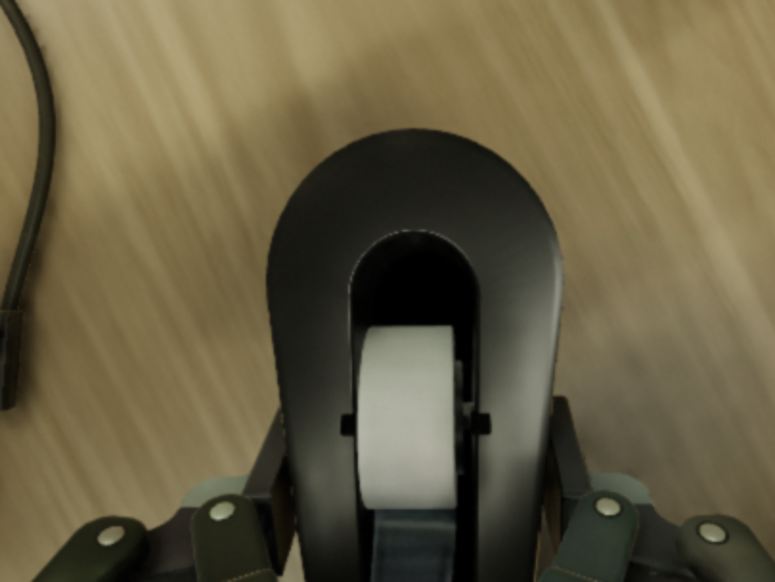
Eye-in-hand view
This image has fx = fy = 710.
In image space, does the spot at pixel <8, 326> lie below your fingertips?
No.
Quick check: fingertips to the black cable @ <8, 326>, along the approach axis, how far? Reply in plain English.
4.2 cm forward.
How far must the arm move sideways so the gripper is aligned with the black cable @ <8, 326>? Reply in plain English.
About 13.4 cm to the left, I think.
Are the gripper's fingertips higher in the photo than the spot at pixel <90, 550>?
Yes.
